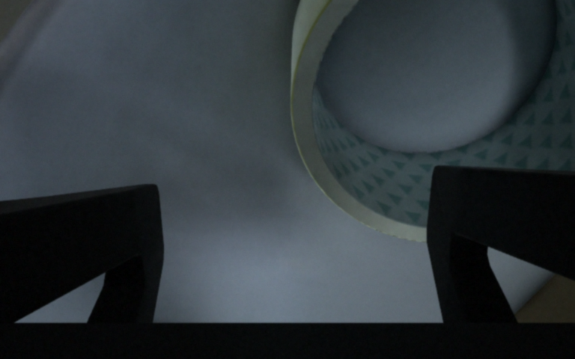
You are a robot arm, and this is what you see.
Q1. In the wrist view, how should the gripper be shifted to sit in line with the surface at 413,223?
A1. Right by 35 millimeters; down by 34 millimeters.

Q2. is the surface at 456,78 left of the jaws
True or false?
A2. False.

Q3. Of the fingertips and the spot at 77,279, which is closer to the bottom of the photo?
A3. The spot at 77,279.

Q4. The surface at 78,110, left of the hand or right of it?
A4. Left.

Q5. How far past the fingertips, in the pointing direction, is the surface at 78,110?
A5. 103 millimeters.

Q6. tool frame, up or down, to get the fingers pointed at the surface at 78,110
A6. Down.

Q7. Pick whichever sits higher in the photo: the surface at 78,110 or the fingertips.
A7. The surface at 78,110.

